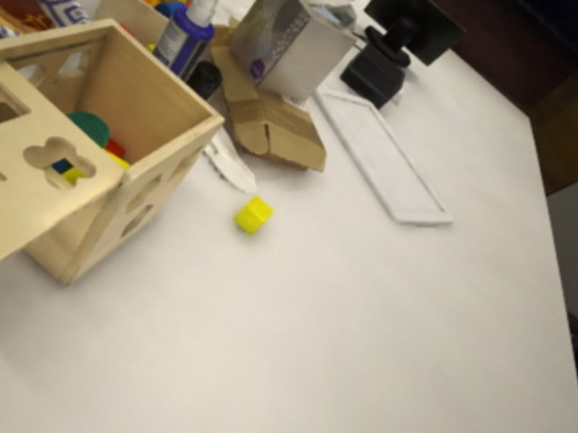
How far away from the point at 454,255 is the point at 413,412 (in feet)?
1.238

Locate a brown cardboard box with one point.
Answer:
[280, 140]

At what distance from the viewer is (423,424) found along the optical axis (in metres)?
0.571

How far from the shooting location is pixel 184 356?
436 millimetres

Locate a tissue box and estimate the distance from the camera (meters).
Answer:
(274,45), 0.687 meters

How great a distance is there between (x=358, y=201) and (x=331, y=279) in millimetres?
207

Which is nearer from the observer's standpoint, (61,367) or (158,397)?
(61,367)

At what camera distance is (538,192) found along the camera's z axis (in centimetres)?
148.0

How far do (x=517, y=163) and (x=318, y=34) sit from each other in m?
1.096

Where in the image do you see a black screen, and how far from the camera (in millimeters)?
(399,16), 1411 millimeters

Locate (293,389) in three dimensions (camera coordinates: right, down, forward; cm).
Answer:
(0.4, 16.6, 48.9)

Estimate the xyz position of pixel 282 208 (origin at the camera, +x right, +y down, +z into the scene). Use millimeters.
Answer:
(-9, -11, 665)

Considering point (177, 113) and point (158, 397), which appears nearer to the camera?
point (158, 397)

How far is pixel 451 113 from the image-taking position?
4.824ft

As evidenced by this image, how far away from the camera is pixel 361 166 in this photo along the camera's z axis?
0.869 m

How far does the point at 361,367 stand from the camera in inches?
22.30

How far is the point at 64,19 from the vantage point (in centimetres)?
60.0

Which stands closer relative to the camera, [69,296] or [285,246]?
[69,296]

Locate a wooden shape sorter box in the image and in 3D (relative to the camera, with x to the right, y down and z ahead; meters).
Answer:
(162,140), at (-0.121, -0.072, 0.465)

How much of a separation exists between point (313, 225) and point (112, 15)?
0.405 meters

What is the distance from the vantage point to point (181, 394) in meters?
0.413
